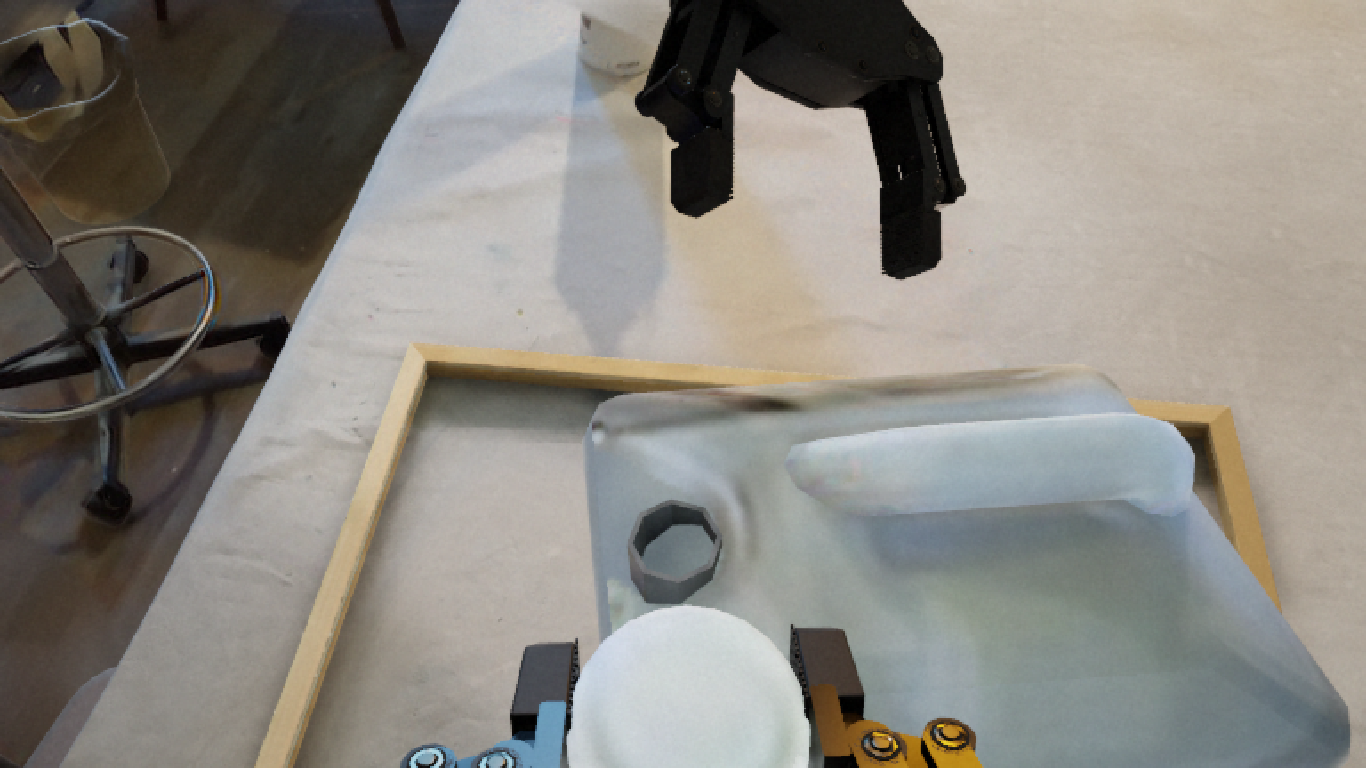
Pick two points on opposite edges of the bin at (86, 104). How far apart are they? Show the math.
True size ≈ 36.2 cm
Opposite edges: (46, 26), (106, 223)
Apparent size = sqrt((106 - 46)^2 + (223 - 26)^2) = 206 px
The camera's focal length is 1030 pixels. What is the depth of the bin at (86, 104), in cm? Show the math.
Distance from the camera = focal length * true size / apparent size = 1030 * 36.2 / 206 = 181.0 cm
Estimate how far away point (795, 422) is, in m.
0.290
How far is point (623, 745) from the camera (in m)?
0.153
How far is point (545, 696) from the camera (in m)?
0.156
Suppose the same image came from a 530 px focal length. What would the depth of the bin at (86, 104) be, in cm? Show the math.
Distance from the camera = focal length * true size / apparent size = 530 * 36.2 / 206 = 93.1 cm
